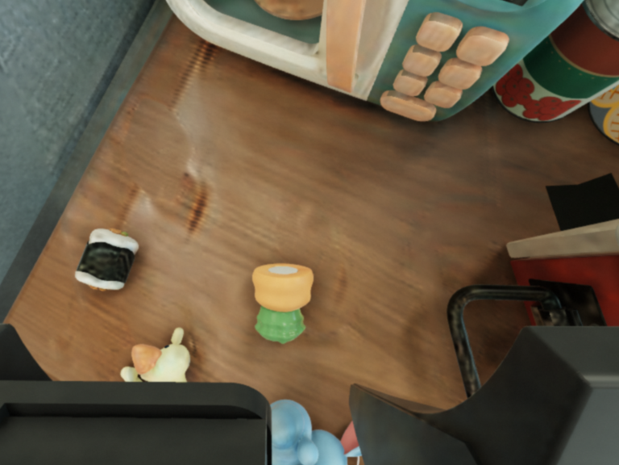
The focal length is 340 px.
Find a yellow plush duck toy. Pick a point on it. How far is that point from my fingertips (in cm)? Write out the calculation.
Where the fingertips would meet: at (271, 391), depth ≈ 14.9 cm
Yellow plush duck toy: at (159, 367), depth ≈ 21.3 cm
Forward = object depth - fingertip depth = 21.3 - 14.9 = 6.4 cm
Right of the fingertips ≈ -6.9 cm
Down from the fingertips ≈ 1.8 cm
Total distance = sqrt(forward^2 + right^2 + down^2) = sqrt(6.4^2 + (-6.9)^2 + 1.8^2) = 9.6 cm
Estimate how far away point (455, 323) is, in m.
0.188
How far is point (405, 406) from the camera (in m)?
0.095
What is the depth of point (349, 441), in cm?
20.6
